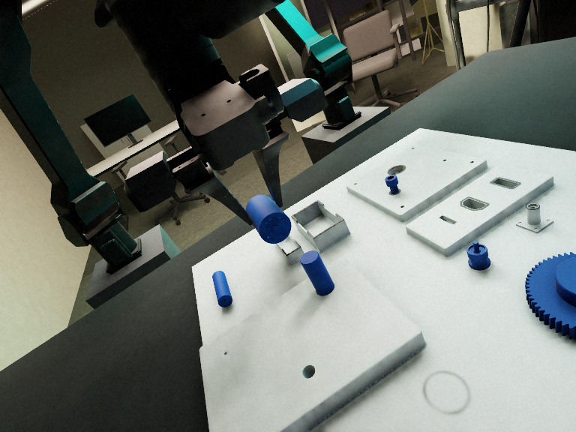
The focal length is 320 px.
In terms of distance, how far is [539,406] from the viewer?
157mm

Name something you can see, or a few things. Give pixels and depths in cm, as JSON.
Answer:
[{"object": "thin blue cylinder", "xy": [223, 295], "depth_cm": 32.0}, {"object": "small blue peg", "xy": [478, 259], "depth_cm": 22.9}, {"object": "large blue cylinder", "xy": [265, 211], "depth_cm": 30.6}, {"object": "smooth blue cylinder", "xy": [317, 275], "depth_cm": 25.1}]

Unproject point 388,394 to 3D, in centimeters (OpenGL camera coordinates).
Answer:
(6.0, -10.8, -19.2)

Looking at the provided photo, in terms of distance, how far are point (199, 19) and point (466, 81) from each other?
52.7cm

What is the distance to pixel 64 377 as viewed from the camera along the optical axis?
35.8 centimetres

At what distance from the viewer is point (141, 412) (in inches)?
10.67

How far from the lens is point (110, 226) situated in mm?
540

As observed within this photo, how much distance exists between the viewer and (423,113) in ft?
1.73

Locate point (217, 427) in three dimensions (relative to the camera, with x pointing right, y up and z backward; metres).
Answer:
(-0.046, -0.138, -0.207)

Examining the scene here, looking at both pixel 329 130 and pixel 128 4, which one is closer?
pixel 128 4

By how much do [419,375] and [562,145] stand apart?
0.28 m

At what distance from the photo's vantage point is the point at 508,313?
20.1 cm

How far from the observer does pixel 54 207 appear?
48.2cm

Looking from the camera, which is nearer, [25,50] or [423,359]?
[423,359]

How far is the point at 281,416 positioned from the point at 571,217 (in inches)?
9.89

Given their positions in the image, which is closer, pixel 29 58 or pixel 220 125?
pixel 220 125

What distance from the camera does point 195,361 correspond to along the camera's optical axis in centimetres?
29.2

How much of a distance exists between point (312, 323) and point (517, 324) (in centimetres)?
13.1
